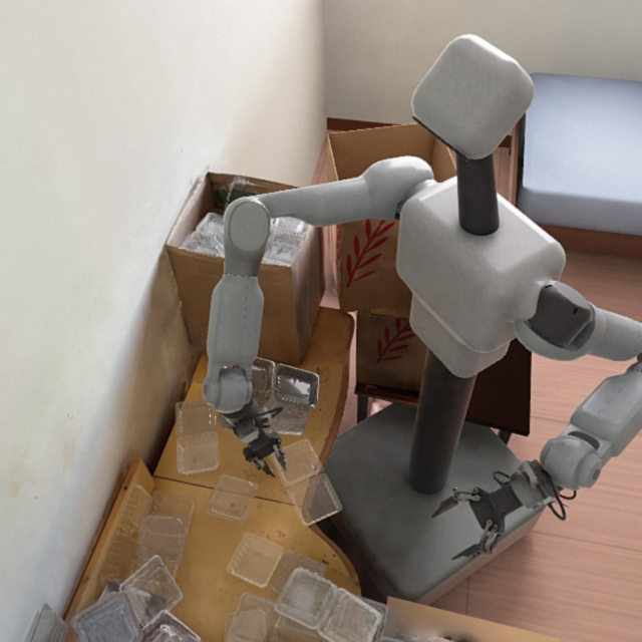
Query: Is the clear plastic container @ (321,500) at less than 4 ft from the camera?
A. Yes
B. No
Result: B
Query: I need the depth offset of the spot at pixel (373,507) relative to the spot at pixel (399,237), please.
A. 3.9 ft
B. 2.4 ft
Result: B
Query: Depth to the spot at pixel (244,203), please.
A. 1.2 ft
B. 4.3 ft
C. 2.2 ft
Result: B
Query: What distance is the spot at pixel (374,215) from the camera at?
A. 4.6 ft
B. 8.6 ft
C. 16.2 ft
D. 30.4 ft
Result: A
